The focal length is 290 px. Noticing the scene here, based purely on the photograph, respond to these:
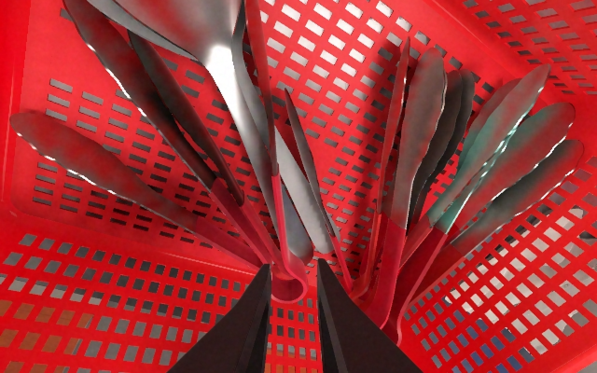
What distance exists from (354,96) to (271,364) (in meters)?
0.216

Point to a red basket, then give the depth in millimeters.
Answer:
(461, 32), 189 millimeters

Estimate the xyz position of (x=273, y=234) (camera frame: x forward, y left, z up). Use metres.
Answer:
(0.253, 0.022, -0.042)

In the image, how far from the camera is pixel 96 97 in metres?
0.178

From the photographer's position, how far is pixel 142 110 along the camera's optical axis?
0.502ft

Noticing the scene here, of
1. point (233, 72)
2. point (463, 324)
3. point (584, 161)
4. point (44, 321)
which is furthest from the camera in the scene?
point (44, 321)

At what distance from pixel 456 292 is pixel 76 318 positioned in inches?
14.16

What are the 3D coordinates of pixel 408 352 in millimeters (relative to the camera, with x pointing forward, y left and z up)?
(287, -109, -166)

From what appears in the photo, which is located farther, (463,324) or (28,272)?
(463,324)

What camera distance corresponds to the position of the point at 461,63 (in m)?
0.203

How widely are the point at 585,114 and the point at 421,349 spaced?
24.0 cm

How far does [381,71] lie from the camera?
0.645 ft

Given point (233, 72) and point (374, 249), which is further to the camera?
point (374, 249)

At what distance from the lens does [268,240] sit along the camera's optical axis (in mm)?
231

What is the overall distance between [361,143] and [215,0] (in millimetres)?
132

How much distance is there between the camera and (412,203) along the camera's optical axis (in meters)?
0.213

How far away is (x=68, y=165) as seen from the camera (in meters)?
0.162

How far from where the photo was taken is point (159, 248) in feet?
0.792
